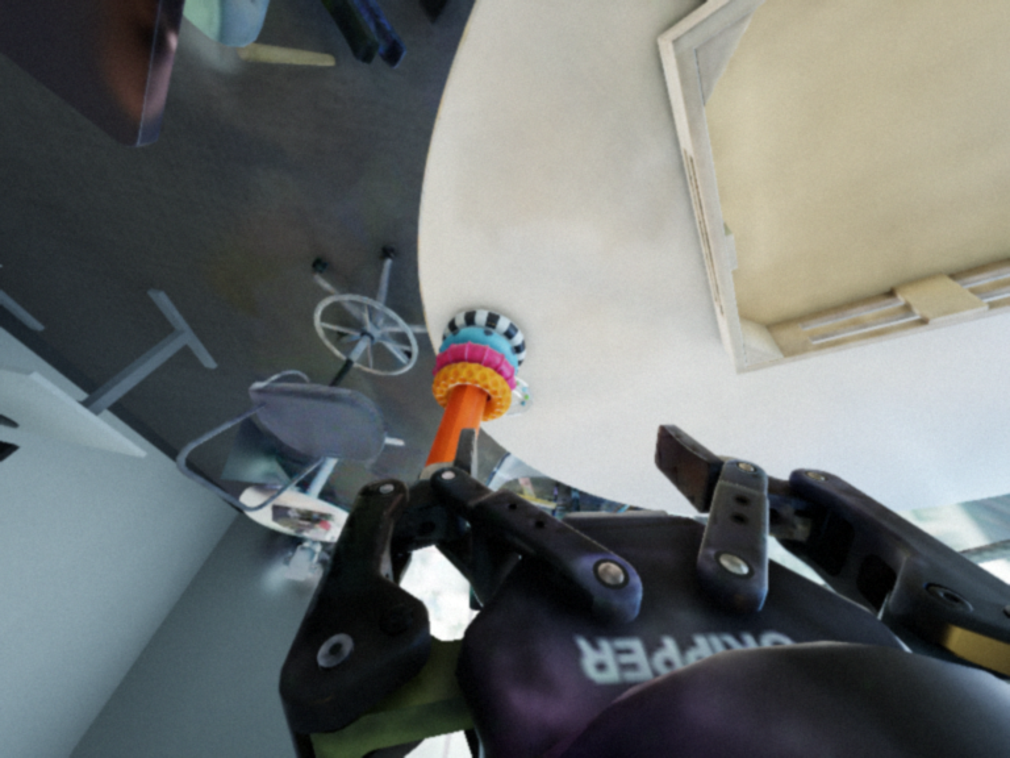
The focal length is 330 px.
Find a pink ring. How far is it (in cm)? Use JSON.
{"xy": [496, 359], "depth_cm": 34.8}
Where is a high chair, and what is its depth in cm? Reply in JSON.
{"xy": [311, 430], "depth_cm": 136.7}
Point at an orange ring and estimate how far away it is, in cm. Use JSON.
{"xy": [463, 374], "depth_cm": 33.1}
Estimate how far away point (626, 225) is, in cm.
30.0
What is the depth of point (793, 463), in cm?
51.7
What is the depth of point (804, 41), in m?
0.20
